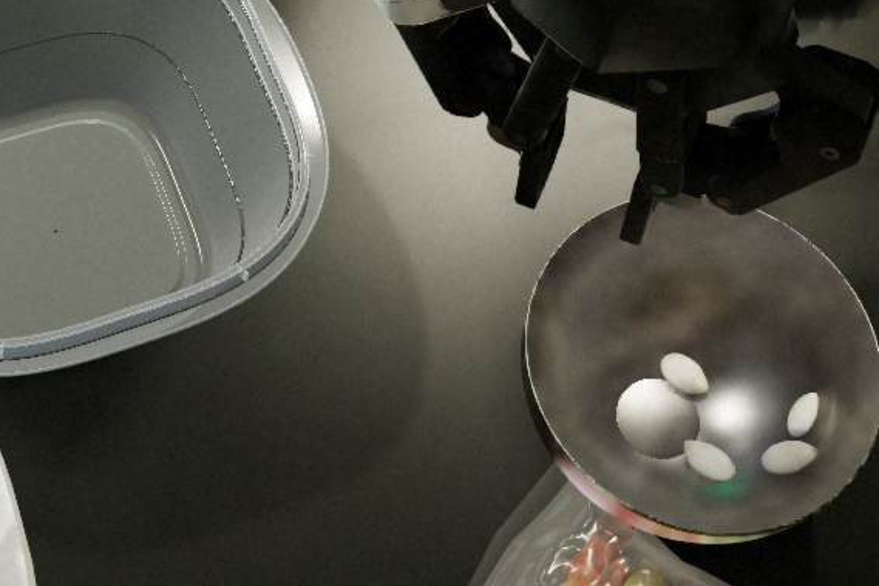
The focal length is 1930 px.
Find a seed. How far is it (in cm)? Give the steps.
Location: (699, 452)
Endpoints: (684, 449), (735, 474)
Span in pixels = sqrt((735 - 684)^2 + (474 - 449)^2) = 57 px
True span: about 2.0 cm
Distance = focal length * true span / span in pixels = 1930 * 2.0 / 57 = 67.7 cm
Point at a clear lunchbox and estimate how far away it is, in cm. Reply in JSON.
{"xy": [105, 126], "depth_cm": 72.4}
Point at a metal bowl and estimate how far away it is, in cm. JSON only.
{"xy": [587, 323], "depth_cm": 69.1}
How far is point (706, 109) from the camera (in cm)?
51.2
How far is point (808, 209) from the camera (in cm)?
73.9
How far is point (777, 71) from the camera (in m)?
0.49
